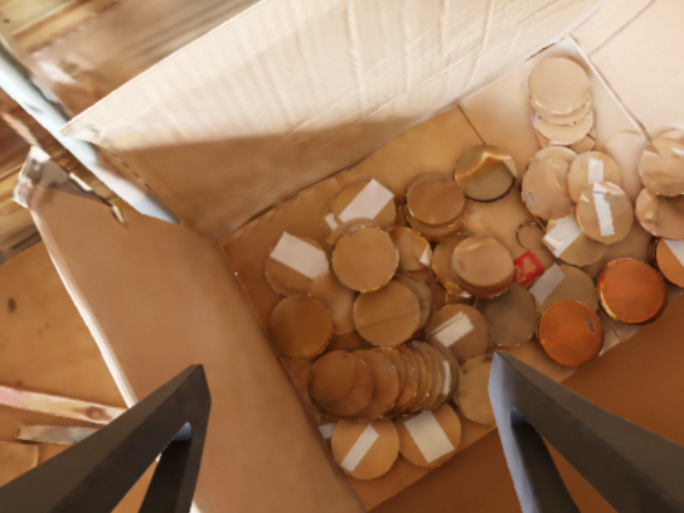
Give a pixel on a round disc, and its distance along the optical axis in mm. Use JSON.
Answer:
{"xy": [683, 264], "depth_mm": 322}

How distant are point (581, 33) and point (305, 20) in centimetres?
28.4

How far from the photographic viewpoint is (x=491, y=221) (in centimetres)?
34.4

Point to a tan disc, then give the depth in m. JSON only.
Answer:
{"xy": [396, 306], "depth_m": 0.317}

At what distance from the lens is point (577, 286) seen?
32.6 centimetres

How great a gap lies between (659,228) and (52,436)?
45.2 centimetres

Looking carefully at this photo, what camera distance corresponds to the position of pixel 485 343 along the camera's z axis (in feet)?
1.047

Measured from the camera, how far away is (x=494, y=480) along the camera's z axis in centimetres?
26.1

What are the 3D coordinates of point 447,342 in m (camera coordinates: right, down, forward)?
(0.081, 0.065, 0.321)

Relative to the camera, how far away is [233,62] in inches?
7.83

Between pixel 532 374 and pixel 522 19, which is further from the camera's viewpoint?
pixel 522 19

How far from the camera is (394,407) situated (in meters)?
0.303

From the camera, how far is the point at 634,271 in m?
0.322

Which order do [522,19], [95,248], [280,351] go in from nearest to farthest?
[95,248] < [522,19] < [280,351]

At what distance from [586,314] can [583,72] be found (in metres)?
0.200

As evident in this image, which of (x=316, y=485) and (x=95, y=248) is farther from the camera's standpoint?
(x=316, y=485)

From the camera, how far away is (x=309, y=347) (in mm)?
322

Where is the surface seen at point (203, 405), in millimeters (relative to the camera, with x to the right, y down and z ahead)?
(-36, 39, 110)

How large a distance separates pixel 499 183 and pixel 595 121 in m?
0.101
